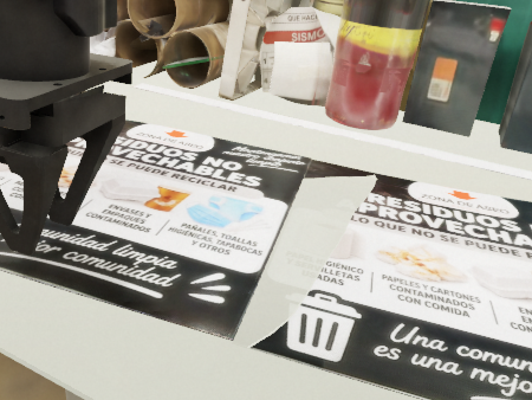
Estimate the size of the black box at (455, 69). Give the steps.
Actual size ≈ 16.4 cm
Opposite edges: (440, 130), (472, 2)
Size in pixels = sqrt((472 - 440)^2 + (130 - 2)^2) = 132 px
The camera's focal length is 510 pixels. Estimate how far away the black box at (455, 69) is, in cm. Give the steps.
Distance from the camera = focal length * actual size / size in pixels = 510 * 16.4 / 132 = 63.4 cm
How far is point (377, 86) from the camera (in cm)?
63.4
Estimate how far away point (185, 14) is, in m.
0.74
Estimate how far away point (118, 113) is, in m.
0.29
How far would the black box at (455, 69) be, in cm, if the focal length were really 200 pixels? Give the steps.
Distance from the camera = focal length * actual size / size in pixels = 200 * 16.4 / 132 = 24.8 cm
